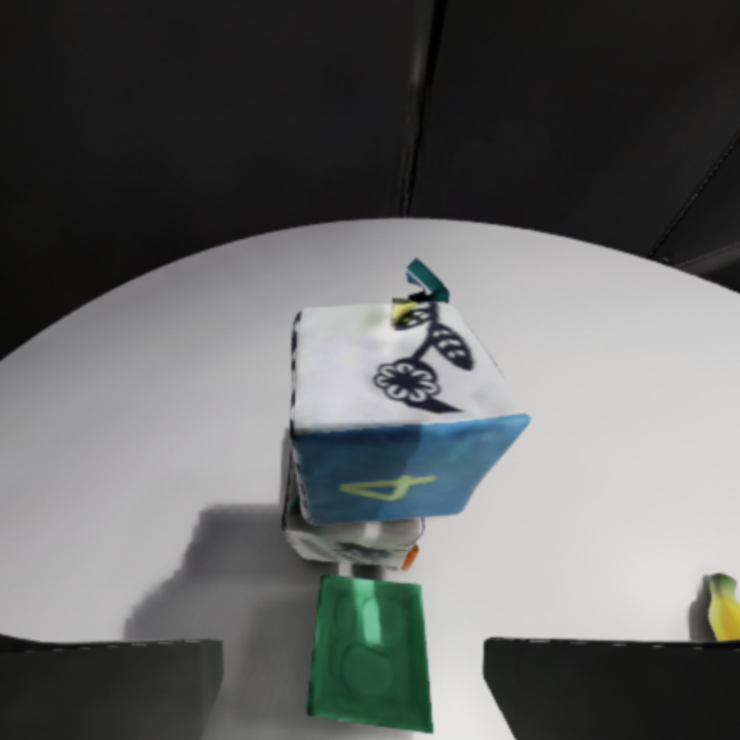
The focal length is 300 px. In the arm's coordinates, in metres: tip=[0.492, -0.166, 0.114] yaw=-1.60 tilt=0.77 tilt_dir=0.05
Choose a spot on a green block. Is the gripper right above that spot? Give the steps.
Green block: at (381, 678)
Spot straight below the gripper: (355, 652)
Error right in the image: about 0.012 m
Error up in the image: about -0.010 m
Image right, in the arm's axes = (cos(yaw), sin(yaw)) = (cos(-1.60), sin(-1.60)) = (-0.029, -1.000)
Image up, in the arm's axes = (-sin(yaw), cos(yaw)) = (1.000, -0.029)
Move = error right * image right + error up * image up = 0.012 * (-0.029, -1.000) + (-0.010) * (1.000, -0.029) = (-0.010, -0.012) m
Goal = tip + move = (0.492, -0.166) + (-0.010, -0.012) = (0.482, -0.178) m
Length of the move = sqrt((-0.010)^2 + (-0.012)^2) = 0.016 m
Lined up (within 0.02 m)? 0.016 < 0.02, so yes
